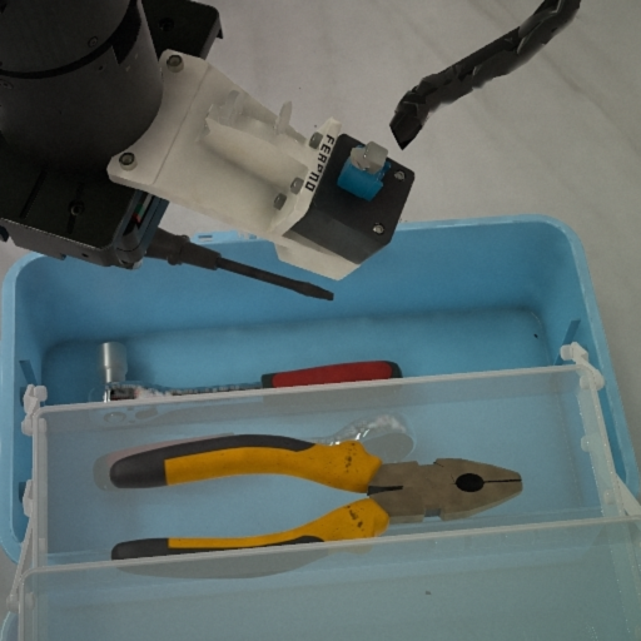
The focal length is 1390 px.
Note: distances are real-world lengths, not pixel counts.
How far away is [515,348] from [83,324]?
0.702ft

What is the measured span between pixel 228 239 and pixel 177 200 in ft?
0.613

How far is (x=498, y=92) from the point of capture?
2.573 feet

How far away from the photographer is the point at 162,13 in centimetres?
48.3

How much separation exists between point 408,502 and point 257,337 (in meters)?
0.168

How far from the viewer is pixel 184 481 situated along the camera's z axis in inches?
22.15

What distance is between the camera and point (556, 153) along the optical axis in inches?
30.02

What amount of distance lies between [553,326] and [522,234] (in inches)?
2.09

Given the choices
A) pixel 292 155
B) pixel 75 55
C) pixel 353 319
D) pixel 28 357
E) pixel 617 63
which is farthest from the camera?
pixel 617 63

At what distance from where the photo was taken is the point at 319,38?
80.2 centimetres

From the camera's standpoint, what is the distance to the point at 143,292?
66.3 centimetres

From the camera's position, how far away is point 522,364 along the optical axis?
68.9 cm

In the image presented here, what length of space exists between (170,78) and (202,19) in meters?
0.029

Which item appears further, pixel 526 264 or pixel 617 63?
pixel 617 63

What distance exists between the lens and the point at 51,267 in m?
0.640

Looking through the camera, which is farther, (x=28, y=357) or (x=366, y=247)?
(x=28, y=357)

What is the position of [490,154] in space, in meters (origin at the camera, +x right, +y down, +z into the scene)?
(0.093, -0.091, 0.761)

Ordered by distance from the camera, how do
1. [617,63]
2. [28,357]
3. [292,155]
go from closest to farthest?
[292,155] → [28,357] → [617,63]

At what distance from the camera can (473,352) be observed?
692 millimetres

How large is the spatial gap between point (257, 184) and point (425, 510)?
0.161 meters

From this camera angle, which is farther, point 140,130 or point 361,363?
point 361,363

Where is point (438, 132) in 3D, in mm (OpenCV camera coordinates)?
(65, -104, 768)

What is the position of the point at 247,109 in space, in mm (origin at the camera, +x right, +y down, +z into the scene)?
(-25, -71, 471)
